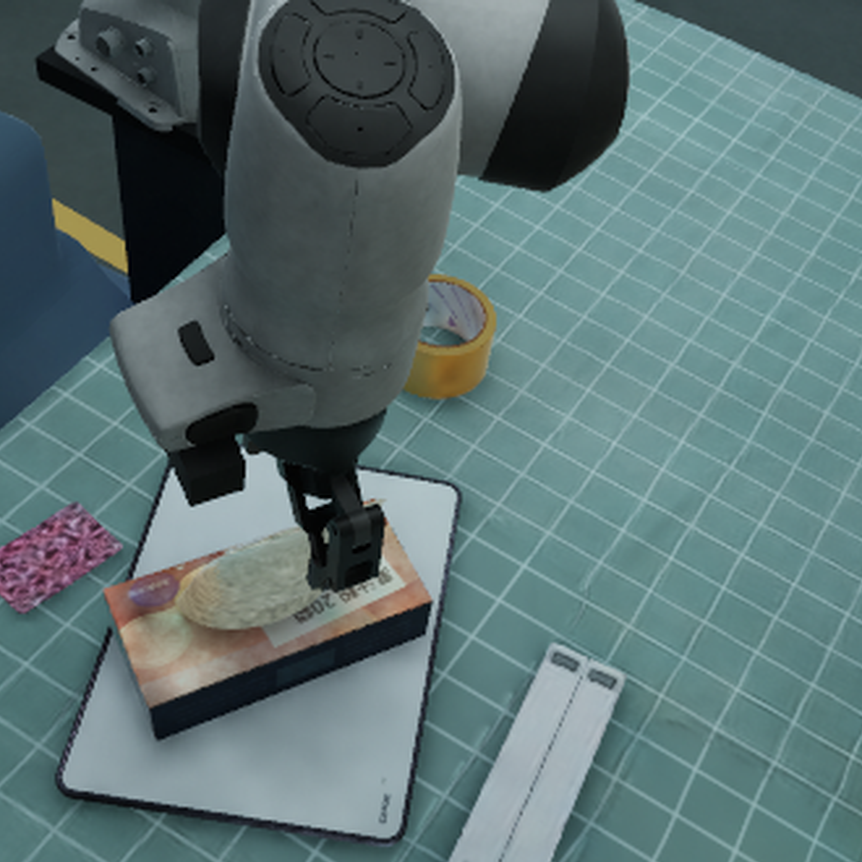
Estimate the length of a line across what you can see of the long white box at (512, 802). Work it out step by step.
Physical span ≈ 6.0 cm
Endpoints: (481, 788), (563, 827)
Span in the image = sqrt((563 - 481)^2 + (827 - 788)^2) = 91 px
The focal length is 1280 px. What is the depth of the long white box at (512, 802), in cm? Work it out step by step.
Depth = focal length * physical span / span in the image = 1280 * 6.0 / 91 = 84.4 cm
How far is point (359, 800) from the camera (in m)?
0.840
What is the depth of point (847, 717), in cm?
95.6
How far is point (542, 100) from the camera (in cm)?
53.3
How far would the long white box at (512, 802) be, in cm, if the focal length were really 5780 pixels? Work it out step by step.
Depth = focal length * physical span / span in the image = 5780 * 6.0 / 91 = 381.1 cm
